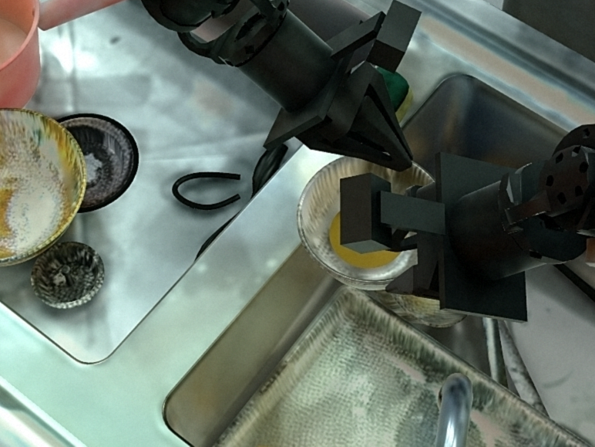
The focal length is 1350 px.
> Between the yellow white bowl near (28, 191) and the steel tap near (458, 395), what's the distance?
Approximately 0.65 metres
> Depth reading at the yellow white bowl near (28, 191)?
Approximately 1.35 metres
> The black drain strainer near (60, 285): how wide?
Approximately 0.07 metres
